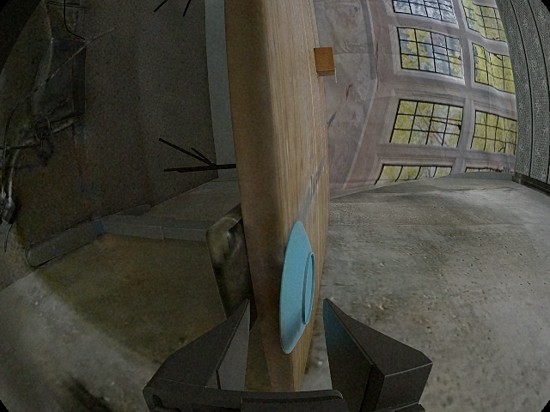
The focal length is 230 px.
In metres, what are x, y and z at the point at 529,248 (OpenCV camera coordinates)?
(0.764, 0.128, 0.381)

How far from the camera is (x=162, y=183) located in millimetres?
1161

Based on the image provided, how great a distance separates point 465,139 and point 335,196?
1.968 feet

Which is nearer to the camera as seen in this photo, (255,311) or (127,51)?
(255,311)

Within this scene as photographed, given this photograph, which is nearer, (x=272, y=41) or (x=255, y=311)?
(x=272, y=41)

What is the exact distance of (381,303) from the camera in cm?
36.0

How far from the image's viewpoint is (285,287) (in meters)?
0.12

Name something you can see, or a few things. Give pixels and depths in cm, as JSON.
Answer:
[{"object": "orange brown block", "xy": [327, 65], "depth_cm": 39.8}]

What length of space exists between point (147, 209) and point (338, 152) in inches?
35.34

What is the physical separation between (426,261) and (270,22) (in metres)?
0.56

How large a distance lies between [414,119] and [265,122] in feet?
2.68

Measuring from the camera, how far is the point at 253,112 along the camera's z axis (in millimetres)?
112

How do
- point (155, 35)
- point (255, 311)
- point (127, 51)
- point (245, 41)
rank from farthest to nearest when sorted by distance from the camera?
point (155, 35) → point (127, 51) → point (255, 311) → point (245, 41)

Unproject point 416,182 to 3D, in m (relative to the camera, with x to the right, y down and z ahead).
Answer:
(0.863, -0.144, 1.231)

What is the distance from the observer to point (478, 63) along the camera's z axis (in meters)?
0.53

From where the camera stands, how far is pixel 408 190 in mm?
1072

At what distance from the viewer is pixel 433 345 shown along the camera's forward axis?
24.4 centimetres

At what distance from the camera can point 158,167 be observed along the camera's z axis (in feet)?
3.68
